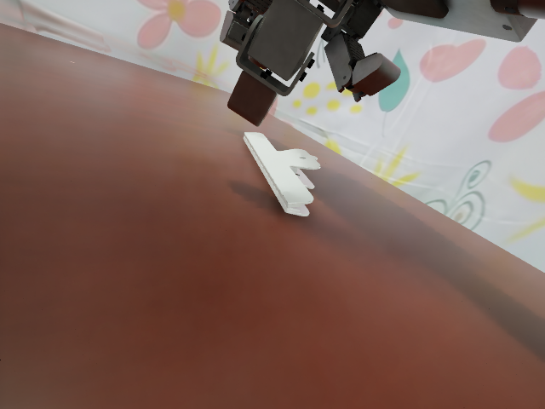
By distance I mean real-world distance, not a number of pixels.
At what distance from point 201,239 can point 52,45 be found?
408mm

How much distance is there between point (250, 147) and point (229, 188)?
102 mm

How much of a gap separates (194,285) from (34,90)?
0.673 feet

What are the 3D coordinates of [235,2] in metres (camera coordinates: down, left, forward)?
(-0.177, 0.033, 0.267)

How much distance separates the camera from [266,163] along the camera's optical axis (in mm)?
233

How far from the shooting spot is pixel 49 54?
0.325 meters

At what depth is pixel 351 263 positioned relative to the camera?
15.4cm

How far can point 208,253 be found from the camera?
0.389 feet

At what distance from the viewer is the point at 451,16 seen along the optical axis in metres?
0.188

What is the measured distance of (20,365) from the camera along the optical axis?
0.205 feet

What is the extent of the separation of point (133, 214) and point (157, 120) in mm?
155

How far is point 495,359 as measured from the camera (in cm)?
12.6

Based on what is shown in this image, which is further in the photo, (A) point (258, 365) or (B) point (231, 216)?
(B) point (231, 216)

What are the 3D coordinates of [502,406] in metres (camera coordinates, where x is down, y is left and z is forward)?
(0.068, -0.078, 0.103)

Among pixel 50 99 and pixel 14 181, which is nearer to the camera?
pixel 14 181

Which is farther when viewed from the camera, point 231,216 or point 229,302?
point 231,216

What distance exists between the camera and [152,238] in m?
0.115
